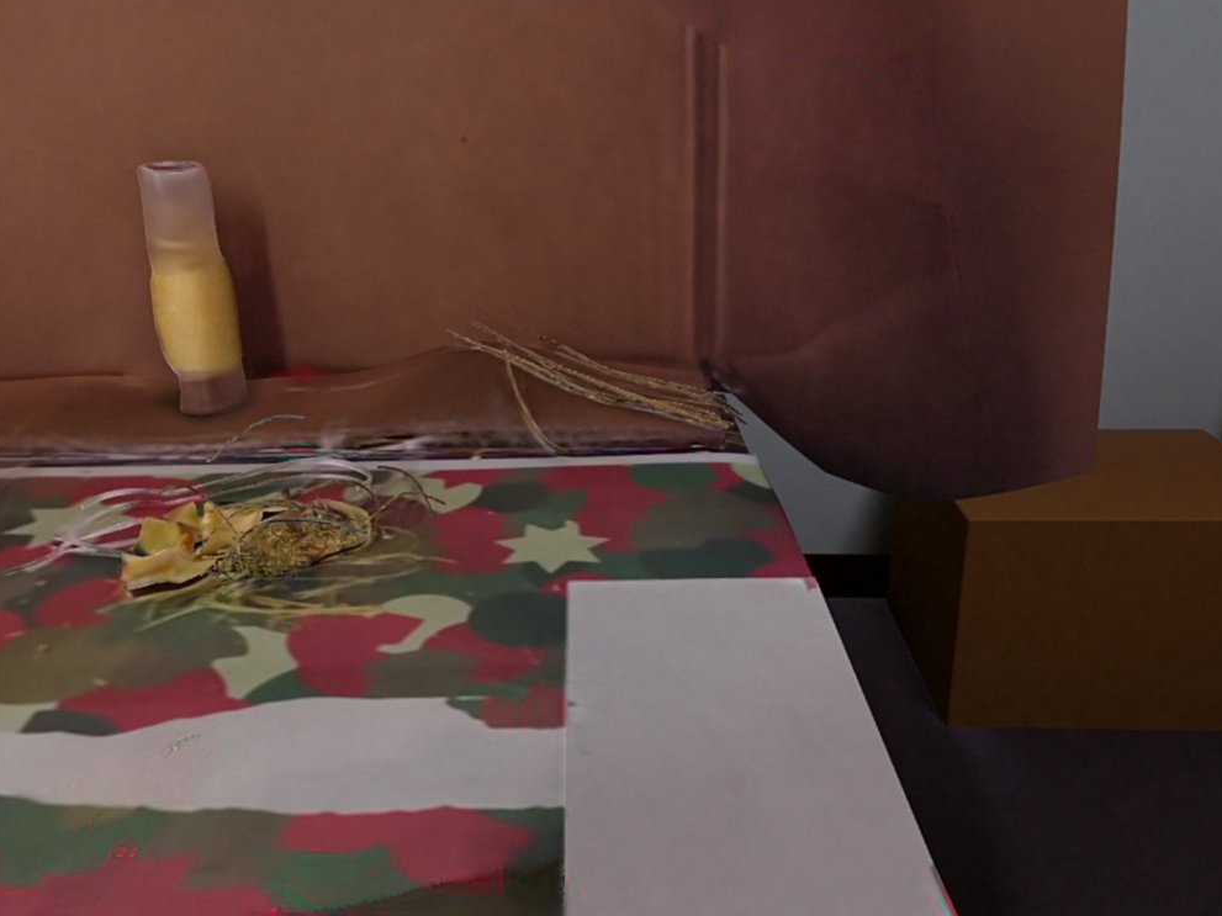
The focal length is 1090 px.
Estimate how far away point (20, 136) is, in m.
0.561
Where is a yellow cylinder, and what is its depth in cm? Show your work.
Location: (207, 369)
Edges: (176, 160), (208, 414)
Apparent span = sqrt((208 - 176)^2 + (414 - 160)^2) = 256 px
Actual span ≈ 12.0 cm
Distance = focal length * actual span / apparent span = 1090 * 12.0 / 256 = 51.1 cm
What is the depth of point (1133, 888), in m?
1.239
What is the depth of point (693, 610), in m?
0.353
